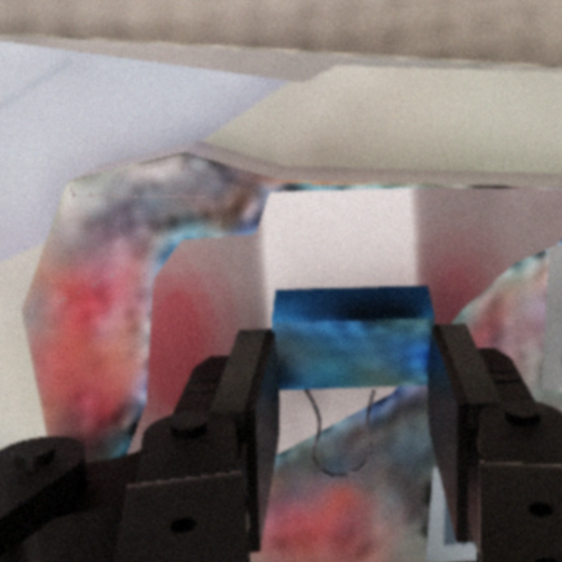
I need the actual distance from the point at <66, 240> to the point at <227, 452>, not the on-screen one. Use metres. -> approx 0.070 m
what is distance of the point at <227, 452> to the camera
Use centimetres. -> The camera is 11.0 cm from the point at <227, 452>.
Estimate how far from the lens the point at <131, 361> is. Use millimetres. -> The point at <131, 361> sits about 170 mm away.
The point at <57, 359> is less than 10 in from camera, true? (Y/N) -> Y
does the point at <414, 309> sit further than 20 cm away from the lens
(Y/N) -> N
